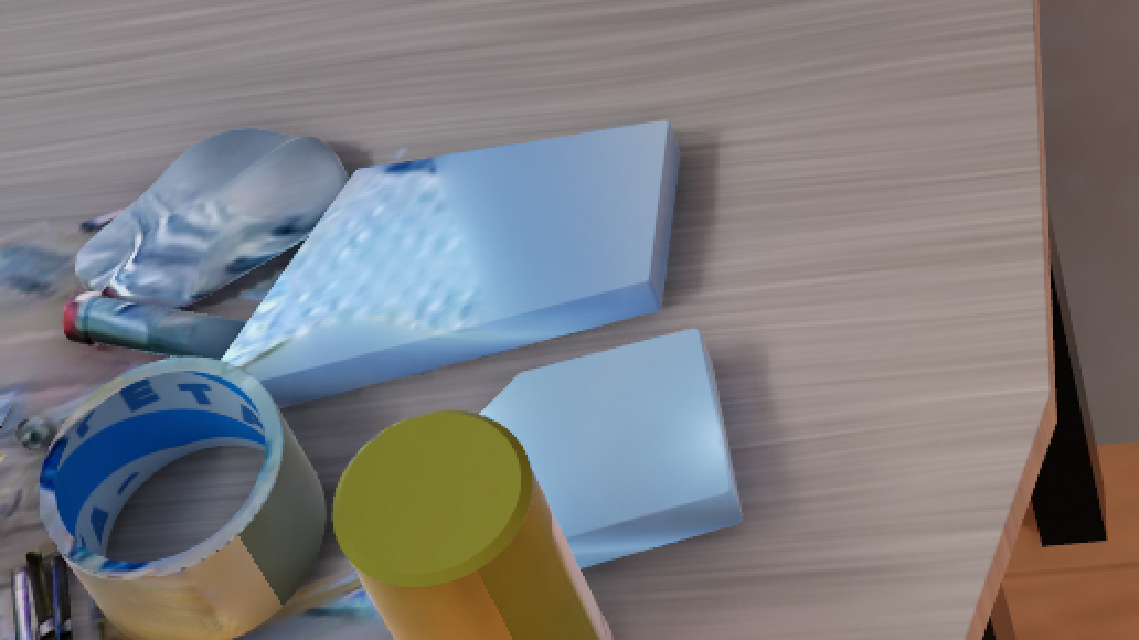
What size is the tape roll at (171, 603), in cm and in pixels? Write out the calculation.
Real span ≈ 10.4 cm
Opposite edges: (105, 384), (264, 622)
Span in pixels = sqrt((264 - 105)^2 + (622 - 384)^2) = 286 px
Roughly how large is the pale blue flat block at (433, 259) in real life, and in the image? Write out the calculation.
Real span ≈ 16.0 cm
Opposite edges: (260, 304), (675, 197)
Span in pixels = sqrt((675 - 260)^2 + (304 - 197)^2) = 429 px
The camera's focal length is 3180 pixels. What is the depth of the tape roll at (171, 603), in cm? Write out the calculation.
Distance from the camera = focal length * real span / span in pixels = 3180 * 10.4 / 286 = 115.6 cm
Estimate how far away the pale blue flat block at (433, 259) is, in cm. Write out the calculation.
Distance from the camera = focal length * real span / span in pixels = 3180 * 16.0 / 429 = 118.6 cm
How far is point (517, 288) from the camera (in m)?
1.165
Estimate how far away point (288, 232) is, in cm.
121.1
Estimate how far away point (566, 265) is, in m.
1.166
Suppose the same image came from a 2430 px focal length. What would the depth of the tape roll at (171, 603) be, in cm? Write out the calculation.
Distance from the camera = focal length * real span / span in pixels = 2430 * 10.4 / 286 = 88.4 cm
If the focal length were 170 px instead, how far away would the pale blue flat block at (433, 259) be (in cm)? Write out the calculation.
Distance from the camera = focal length * real span / span in pixels = 170 * 16.0 / 429 = 6.3 cm
